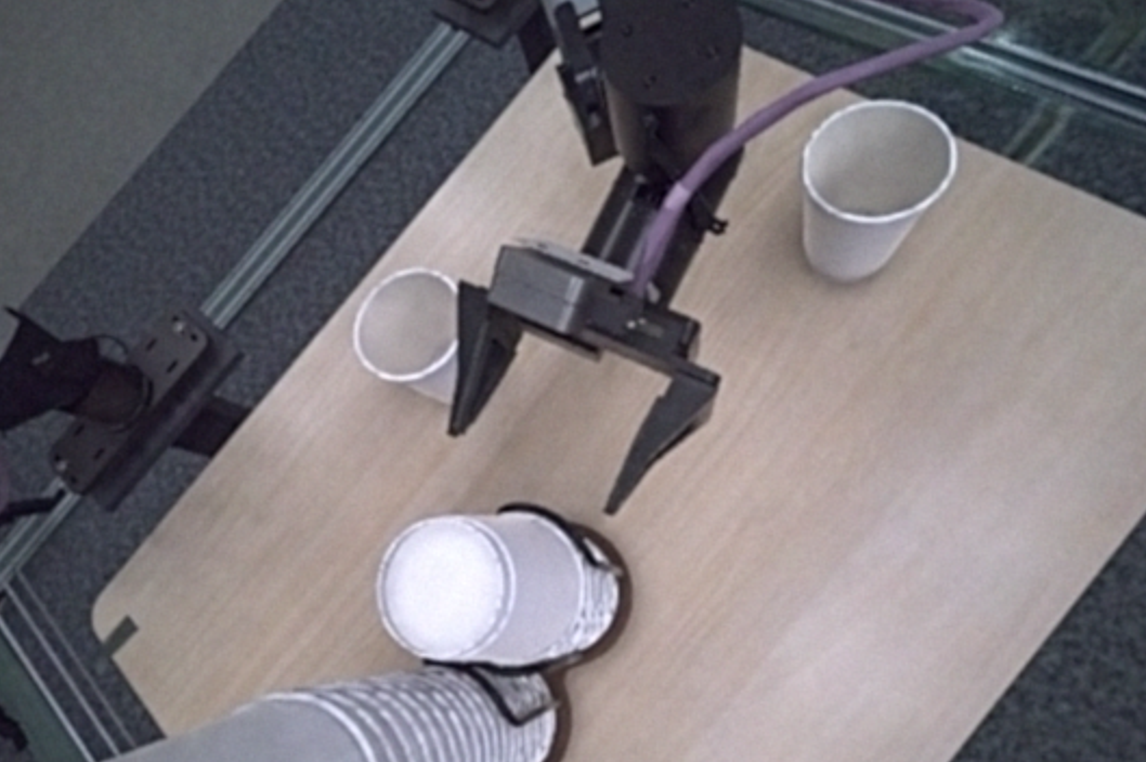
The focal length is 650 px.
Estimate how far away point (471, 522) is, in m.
0.30
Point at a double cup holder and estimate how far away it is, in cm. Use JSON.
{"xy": [555, 678], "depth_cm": 48.4}
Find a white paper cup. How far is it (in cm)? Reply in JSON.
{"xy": [462, 563], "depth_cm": 29.1}
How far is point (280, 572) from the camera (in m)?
0.58
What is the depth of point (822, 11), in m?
1.37
